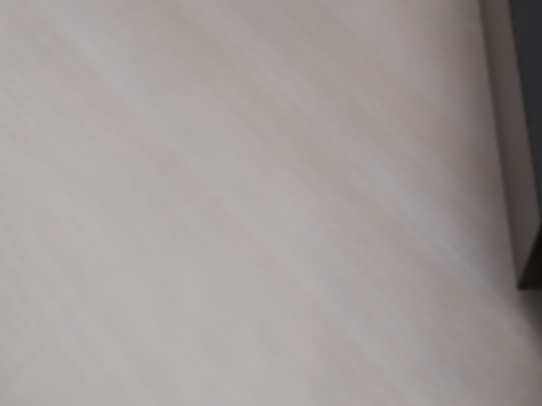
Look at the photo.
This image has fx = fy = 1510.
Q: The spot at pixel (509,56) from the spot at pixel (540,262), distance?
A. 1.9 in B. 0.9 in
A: A
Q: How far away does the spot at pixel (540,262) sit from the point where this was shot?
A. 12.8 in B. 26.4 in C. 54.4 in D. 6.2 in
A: A
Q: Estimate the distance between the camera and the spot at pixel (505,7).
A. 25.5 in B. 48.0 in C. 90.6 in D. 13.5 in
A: D
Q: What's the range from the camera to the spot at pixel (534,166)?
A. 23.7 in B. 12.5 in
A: B
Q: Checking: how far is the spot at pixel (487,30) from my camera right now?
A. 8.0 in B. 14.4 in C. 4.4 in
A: B
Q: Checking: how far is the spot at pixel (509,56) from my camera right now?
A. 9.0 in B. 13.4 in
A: B
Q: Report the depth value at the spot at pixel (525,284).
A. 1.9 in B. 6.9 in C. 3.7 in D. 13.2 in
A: D
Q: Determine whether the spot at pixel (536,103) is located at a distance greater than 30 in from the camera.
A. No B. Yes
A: A
